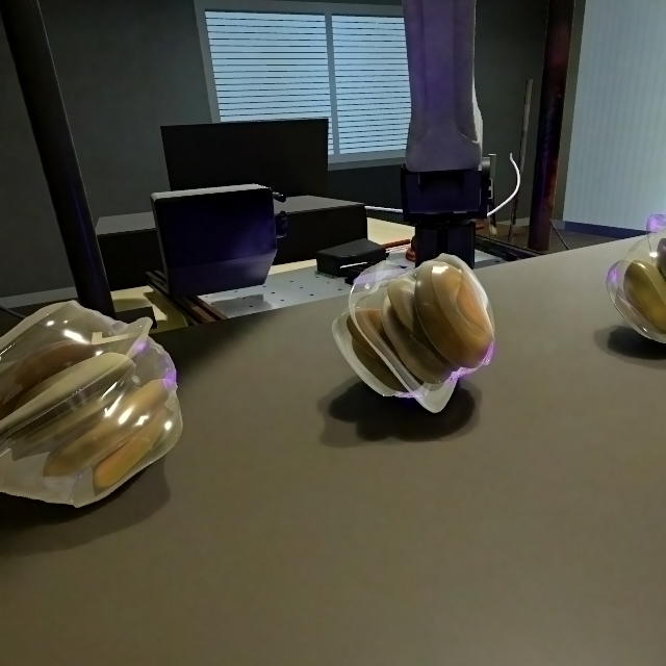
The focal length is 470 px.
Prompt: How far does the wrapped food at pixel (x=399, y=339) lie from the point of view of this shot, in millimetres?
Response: It's about 104mm away.

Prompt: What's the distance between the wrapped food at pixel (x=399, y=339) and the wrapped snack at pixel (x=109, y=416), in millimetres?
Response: Just about 60mm.

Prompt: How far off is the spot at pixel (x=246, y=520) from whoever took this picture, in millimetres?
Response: Around 86mm.

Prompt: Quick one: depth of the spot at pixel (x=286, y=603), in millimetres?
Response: Somewhere near 70mm.

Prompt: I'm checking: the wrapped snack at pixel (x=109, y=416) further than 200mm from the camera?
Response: no

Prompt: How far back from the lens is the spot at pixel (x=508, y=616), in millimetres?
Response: It's 66mm away.

